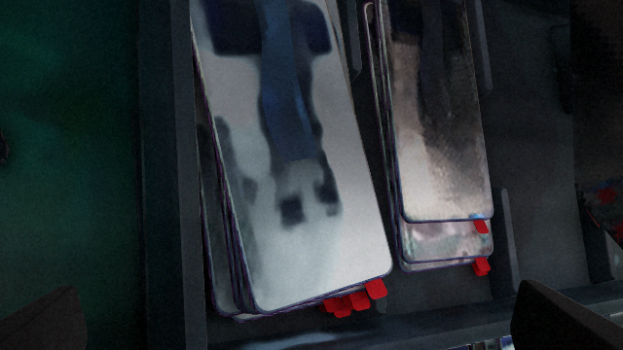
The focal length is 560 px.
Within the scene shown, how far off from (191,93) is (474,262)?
206mm

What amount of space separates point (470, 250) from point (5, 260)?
0.245 meters

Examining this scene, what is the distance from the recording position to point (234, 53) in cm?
24.5

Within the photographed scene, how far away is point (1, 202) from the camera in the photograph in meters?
0.247

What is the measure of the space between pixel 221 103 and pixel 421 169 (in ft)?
0.436

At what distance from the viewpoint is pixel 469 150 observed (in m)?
0.345

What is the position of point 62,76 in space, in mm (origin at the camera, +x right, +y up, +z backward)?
(-119, 47, -270)

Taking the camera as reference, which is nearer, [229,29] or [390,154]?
[229,29]

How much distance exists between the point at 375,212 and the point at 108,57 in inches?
6.07

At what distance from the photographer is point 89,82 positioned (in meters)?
0.277

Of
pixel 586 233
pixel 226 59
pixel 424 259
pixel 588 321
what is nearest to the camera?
pixel 588 321

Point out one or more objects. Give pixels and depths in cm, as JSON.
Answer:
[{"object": "phone screen panel", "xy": [416, 97], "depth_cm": 32.9}]

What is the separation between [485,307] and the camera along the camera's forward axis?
0.333 m

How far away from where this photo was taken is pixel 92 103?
10.86 inches

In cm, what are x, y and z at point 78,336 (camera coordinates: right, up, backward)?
(-4.7, -3.3, -11.3)

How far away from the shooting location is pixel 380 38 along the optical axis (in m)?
0.327

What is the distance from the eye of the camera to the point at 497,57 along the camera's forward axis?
15.49 inches

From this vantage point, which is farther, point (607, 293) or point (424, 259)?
point (607, 293)
